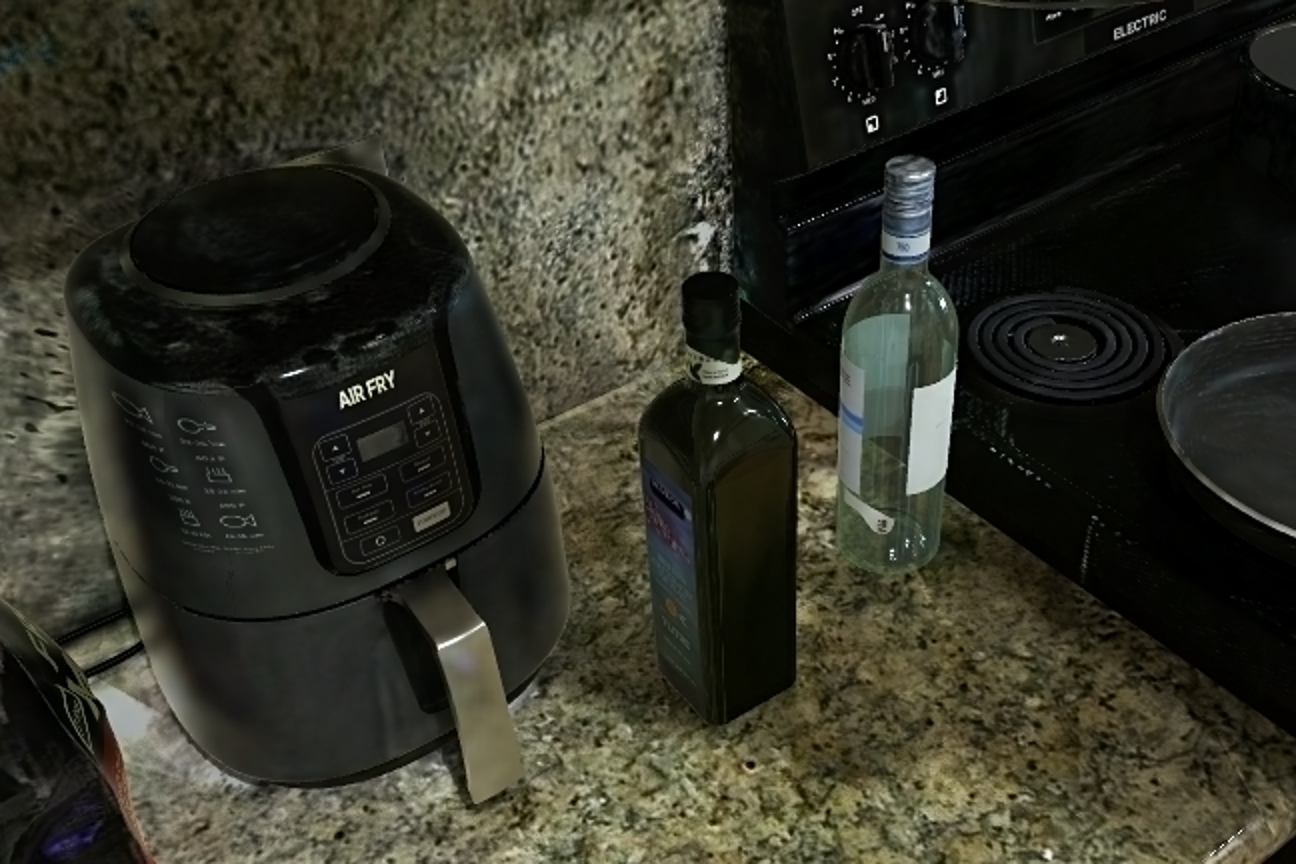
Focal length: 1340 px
What depth does the camera see the dark green oil bottle at column 711, row 623 at, in cm? Answer: about 80.7cm
How wide is the clear glass bottle at column 911, row 433, for grasping purposes, in cm? Answer: about 7.3cm
the dark green oil bottle at column 711, row 623, width
(Unit: cm) Answer: about 9.3cm
Looking at this photo, what's the depth of the air fryer at column 345, row 673, in cm? Answer: about 76.7cm
Which is closest to the camera between the clear glass bottle at column 911, row 433 and the black air fryer at column 285, row 457? Answer: the black air fryer
